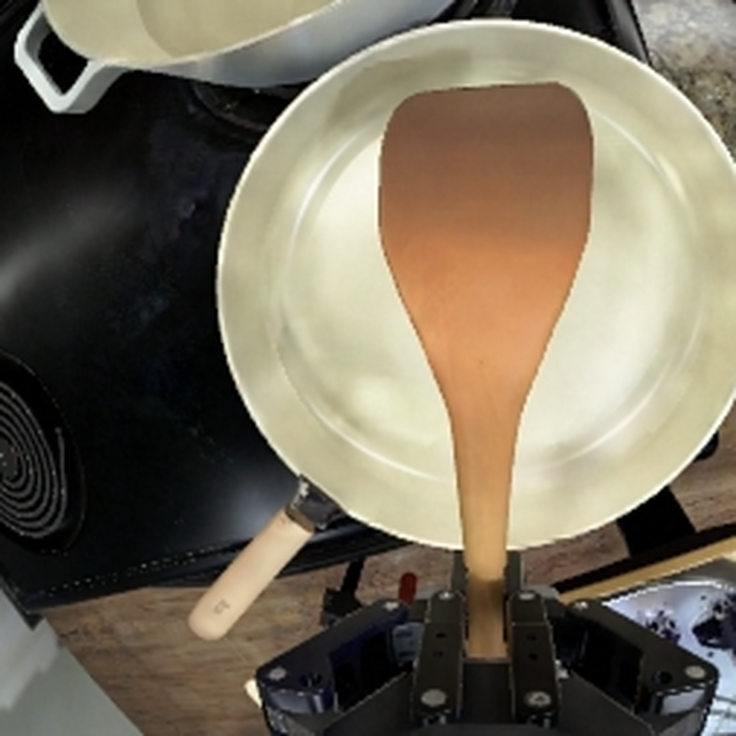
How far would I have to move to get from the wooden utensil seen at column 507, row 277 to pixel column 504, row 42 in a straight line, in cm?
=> 13.7 cm
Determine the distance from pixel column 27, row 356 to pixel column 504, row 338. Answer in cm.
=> 40.8 cm
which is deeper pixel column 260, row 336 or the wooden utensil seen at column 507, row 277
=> pixel column 260, row 336
